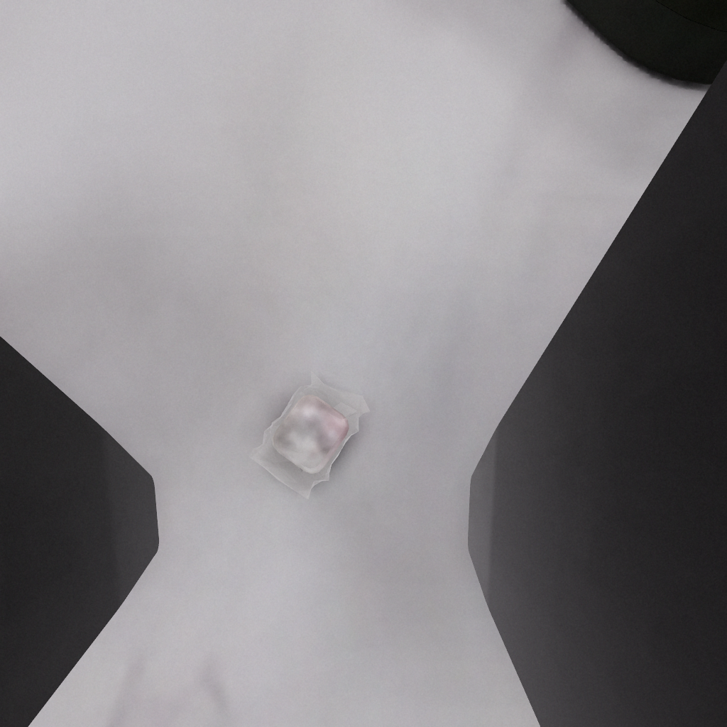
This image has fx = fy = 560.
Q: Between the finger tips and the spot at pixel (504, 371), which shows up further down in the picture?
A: the finger tips
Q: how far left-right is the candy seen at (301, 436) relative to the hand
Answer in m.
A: 0.006 m to the left
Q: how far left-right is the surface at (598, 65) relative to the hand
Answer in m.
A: 0.076 m to the right
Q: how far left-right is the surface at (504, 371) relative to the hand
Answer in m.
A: 0.042 m to the right
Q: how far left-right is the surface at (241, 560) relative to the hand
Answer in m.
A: 0.020 m to the left
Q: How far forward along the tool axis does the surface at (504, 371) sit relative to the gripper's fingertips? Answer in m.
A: about 0.056 m
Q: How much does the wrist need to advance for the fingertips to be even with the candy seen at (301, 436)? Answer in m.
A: about 0.041 m
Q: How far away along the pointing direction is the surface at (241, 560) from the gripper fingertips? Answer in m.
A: about 0.036 m
